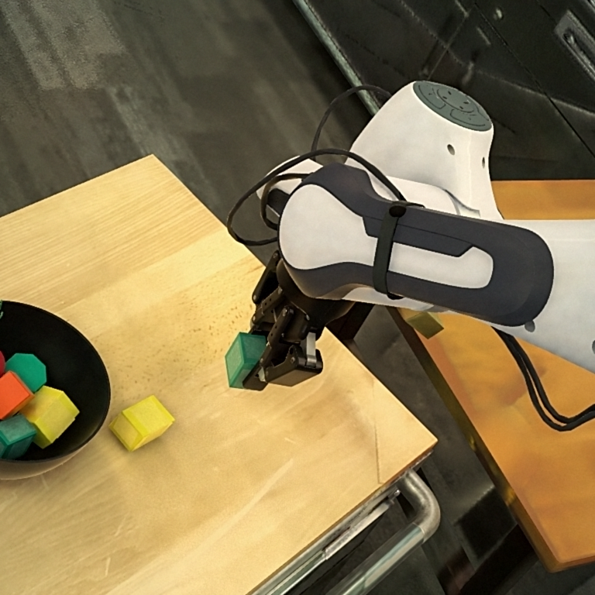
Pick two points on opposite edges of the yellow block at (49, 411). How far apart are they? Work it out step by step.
Actual span ≈ 4.0 cm
Endpoints: (34, 427), (66, 395)
Apparent span = sqrt((66 - 34)^2 + (427 - 395)^2) = 45 px
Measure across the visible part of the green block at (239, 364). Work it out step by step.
Actual span ≈ 5.3 cm
Endpoints: (230, 387), (252, 334)
Apparent span = sqrt((252 - 230)^2 + (387 - 334)^2) = 57 px
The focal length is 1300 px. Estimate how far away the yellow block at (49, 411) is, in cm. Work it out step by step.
Depth = focal length * actual span / apparent span = 1300 * 4.0 / 45 = 115.6 cm
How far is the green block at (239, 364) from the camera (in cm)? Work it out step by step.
Depth = focal length * actual span / apparent span = 1300 * 5.3 / 57 = 120.9 cm
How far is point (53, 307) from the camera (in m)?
1.265
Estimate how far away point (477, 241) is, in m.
0.816
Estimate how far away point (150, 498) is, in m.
1.166
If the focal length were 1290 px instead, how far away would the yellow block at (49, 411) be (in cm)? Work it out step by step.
Depth = focal length * actual span / apparent span = 1290 * 4.0 / 45 = 114.7 cm
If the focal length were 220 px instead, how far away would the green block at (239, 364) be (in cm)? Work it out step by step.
Depth = focal length * actual span / apparent span = 220 * 5.3 / 57 = 20.5 cm
